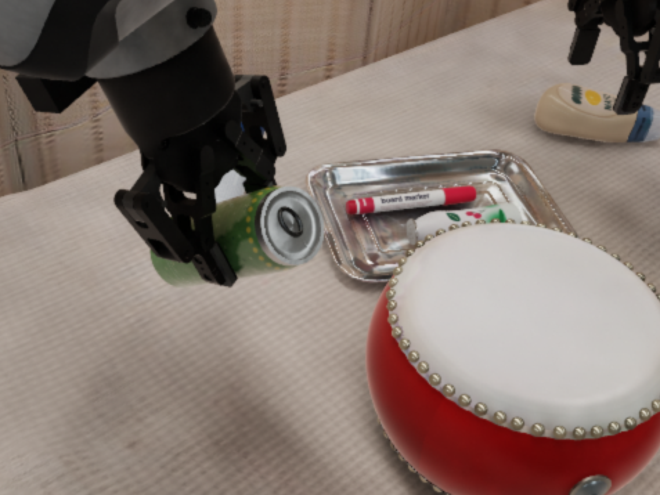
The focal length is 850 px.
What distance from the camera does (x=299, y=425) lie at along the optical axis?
0.70 m

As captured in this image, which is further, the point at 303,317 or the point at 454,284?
the point at 303,317

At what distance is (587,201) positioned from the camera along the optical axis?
96.5cm

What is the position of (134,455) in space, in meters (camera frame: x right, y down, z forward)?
(-0.154, 0.164, 0.666)

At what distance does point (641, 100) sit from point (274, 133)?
1.223 feet

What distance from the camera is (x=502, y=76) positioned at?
3.774 ft

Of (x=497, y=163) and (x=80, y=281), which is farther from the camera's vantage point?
(x=497, y=163)

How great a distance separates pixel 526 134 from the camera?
3.457 feet

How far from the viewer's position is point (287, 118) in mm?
1033

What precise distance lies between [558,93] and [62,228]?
1.953ft

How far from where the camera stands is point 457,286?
0.65 meters

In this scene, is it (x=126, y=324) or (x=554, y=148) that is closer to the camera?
(x=126, y=324)

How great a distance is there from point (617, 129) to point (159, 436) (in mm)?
662

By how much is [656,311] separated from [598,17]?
0.32 meters

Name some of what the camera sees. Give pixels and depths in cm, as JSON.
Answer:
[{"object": "green can", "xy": [292, 226], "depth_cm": 54.3}, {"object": "red drum", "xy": [562, 340], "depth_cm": 62.1}, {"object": "mayonnaise bottle", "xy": [558, 112], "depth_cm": 102.9}]

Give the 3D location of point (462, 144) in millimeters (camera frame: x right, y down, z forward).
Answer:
(158, -123, 1026)

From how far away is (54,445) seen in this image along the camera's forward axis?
2.178 ft

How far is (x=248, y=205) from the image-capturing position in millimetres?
540
